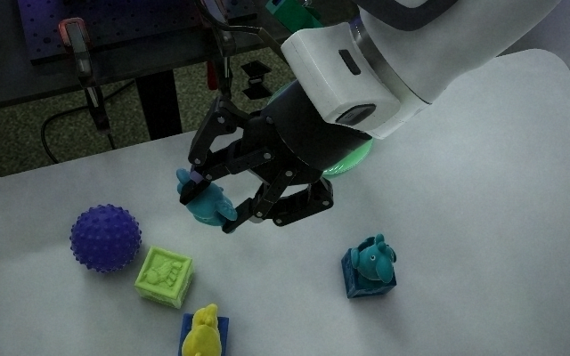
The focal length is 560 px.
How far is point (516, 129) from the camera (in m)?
0.880
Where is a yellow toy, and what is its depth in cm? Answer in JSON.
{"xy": [200, 341], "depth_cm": 57.5}
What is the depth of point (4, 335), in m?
0.682
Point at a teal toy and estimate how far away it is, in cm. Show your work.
Location: (370, 265)
Endpoints: (366, 238), (383, 286)
Span in pixels = sqrt((383 - 366)^2 + (286 - 238)^2) = 51 px
Physical span ≈ 6.3 cm
Depth = focal length * physical span / span in pixels = 560 * 6.3 / 51 = 69.2 cm
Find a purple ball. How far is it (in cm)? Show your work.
Location: (107, 246)
Endpoints: (71, 230), (139, 247)
Span in pixels = sqrt((139 - 71)^2 + (247 - 230)^2) = 70 px
Physical span ≈ 8.3 cm
Depth = focal length * physical span / span in pixels = 560 * 8.3 / 70 = 66.4 cm
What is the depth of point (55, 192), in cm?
76.4
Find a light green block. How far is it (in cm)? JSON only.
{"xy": [168, 273], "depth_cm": 67.9}
